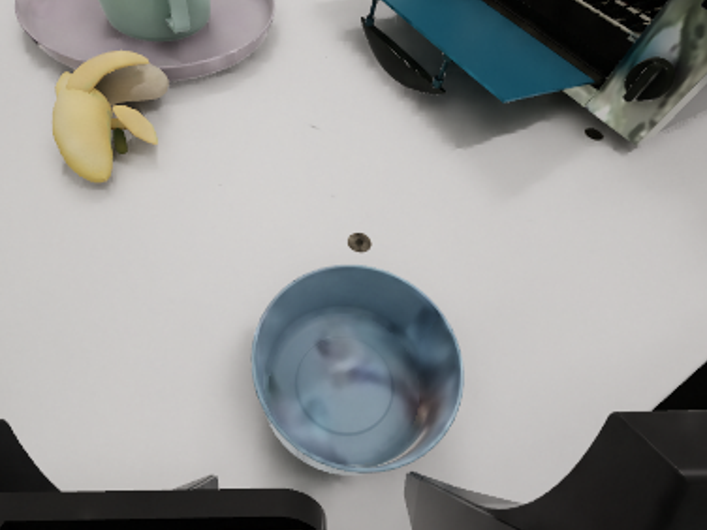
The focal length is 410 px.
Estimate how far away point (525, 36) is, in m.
0.43
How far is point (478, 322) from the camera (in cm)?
29.6
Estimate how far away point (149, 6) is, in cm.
39.5
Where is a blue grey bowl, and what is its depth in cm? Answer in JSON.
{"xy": [373, 397], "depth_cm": 25.5}
